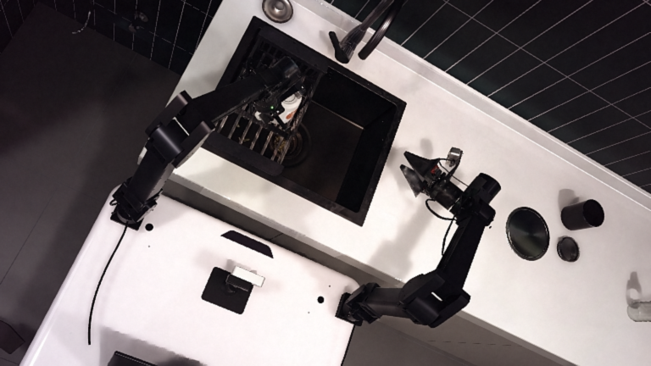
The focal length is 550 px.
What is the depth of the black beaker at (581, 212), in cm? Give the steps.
Real span ~ 8.0 cm
Endpoints: (580, 202), (584, 228)
Apparent span = sqrt((584 - 580)**2 + (228 - 202)**2) = 26 px
Depth = focal length * real span / apparent span = 550 * 8.0 / 26 = 169.2 cm
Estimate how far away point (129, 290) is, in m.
1.279
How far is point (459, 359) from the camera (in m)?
2.425
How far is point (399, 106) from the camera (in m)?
1.606
